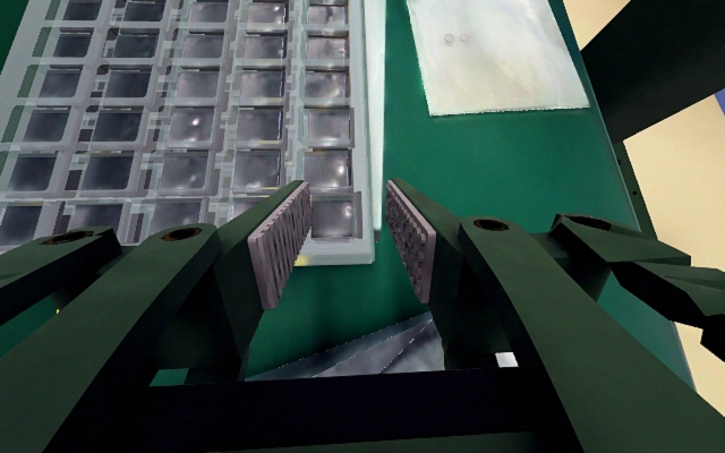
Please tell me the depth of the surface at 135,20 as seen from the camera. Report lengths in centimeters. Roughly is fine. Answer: 15 cm.
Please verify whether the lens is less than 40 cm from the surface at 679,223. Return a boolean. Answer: False
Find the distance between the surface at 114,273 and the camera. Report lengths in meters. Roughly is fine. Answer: 0.03 m.
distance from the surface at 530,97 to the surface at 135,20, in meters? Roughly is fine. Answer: 0.29 m.
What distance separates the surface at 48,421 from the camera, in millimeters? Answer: 15 mm.
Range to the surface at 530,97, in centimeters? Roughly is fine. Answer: 19 cm.
